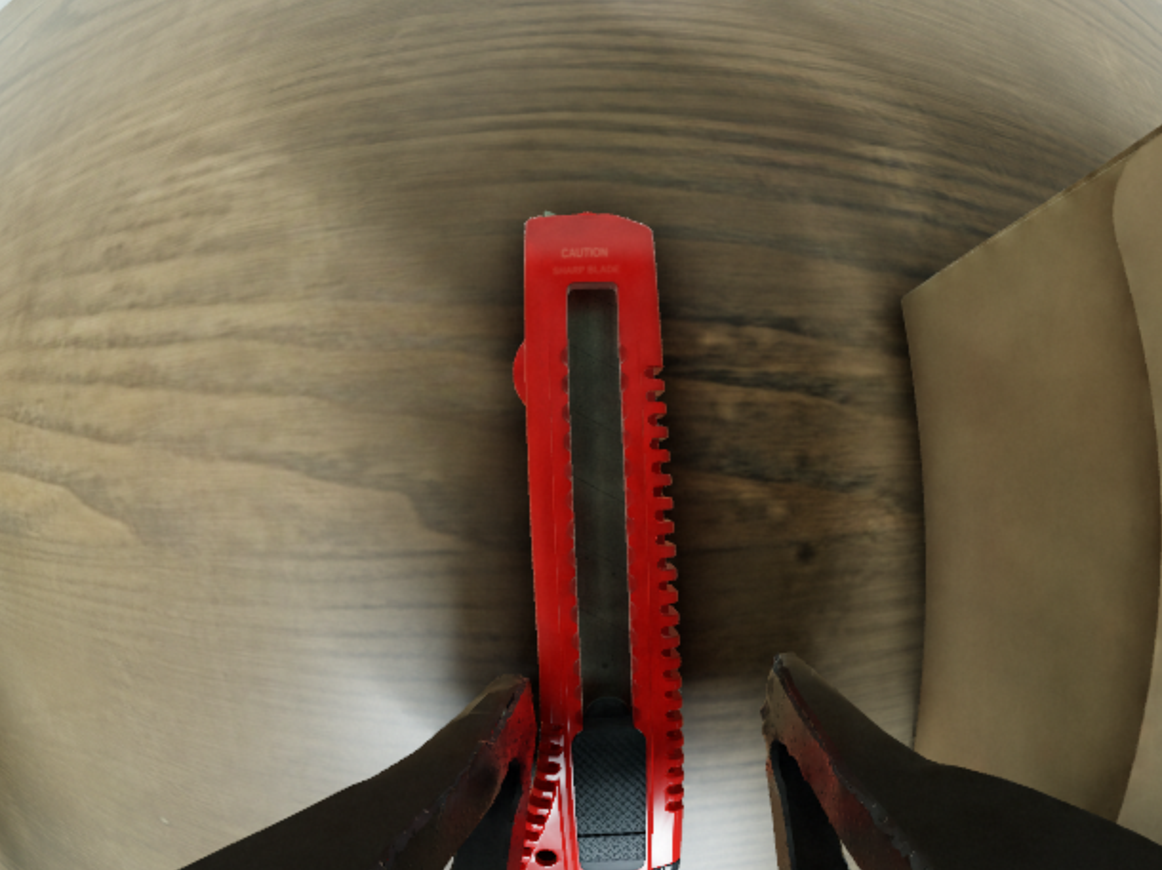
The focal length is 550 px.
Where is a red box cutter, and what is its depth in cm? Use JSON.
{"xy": [606, 693], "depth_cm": 9.2}
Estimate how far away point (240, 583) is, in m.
0.10
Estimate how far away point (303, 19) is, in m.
0.10
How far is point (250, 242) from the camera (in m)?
0.10
